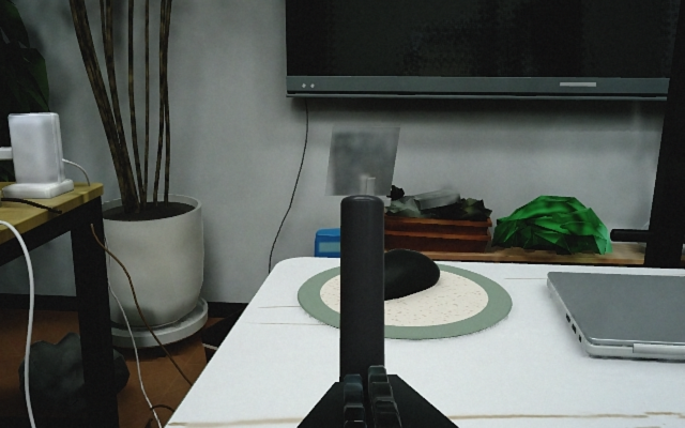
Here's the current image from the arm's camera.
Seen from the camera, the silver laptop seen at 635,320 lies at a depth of 54.6 centimetres.
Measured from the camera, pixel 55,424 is 152.5 centimetres away.
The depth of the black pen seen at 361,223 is 7.8 centimetres.
